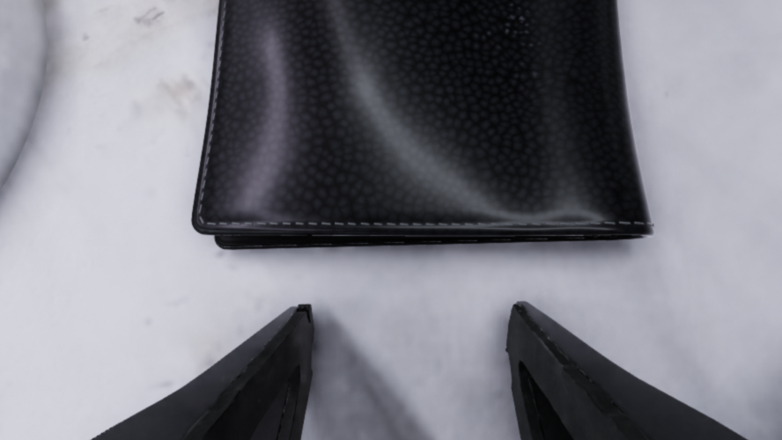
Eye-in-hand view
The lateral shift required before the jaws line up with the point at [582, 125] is 4.2 cm right.
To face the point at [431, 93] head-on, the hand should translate 0.6 cm right and 5.3 cm up.
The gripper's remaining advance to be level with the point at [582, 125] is 1.9 cm.
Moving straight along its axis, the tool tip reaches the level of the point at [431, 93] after 2.5 cm.
